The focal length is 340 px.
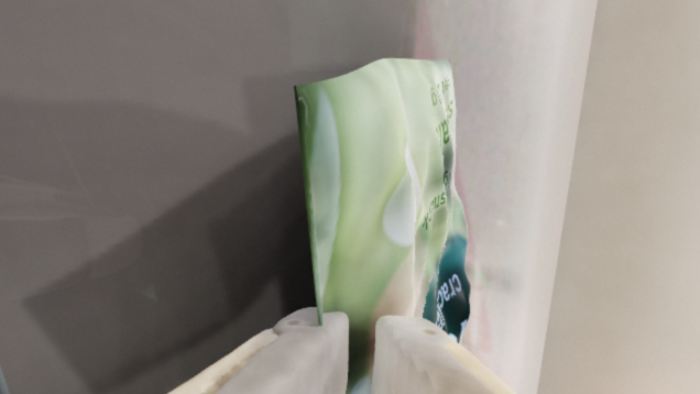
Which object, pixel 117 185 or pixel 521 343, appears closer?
pixel 117 185

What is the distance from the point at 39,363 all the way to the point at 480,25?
31.1 centimetres

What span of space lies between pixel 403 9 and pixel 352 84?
0.511 feet

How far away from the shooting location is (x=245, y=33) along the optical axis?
0.124m

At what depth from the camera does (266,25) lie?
0.425 ft

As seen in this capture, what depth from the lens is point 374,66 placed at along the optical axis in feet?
0.266

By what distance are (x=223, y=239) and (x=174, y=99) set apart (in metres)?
0.050

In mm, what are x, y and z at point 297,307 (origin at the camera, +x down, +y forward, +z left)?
(52, 163, 24)

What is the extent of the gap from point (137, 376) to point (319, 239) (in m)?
0.095

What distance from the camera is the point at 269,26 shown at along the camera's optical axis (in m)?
0.130

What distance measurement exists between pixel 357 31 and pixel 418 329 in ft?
0.471

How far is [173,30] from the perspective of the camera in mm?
107

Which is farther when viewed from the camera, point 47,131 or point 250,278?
point 250,278

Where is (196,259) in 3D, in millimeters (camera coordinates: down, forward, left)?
(22, 122, 52)

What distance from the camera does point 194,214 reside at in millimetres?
120

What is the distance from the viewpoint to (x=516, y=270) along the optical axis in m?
0.498

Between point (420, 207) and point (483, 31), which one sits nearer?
point (420, 207)

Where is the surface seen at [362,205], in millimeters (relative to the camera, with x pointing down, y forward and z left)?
(2, 66, -3)

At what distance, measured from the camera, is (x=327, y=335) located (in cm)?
6.5

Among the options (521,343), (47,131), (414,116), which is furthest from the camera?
(521,343)

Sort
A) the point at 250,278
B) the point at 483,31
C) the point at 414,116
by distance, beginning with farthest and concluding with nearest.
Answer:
the point at 483,31, the point at 250,278, the point at 414,116

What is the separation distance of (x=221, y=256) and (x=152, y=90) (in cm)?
5.9

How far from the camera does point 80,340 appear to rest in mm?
101
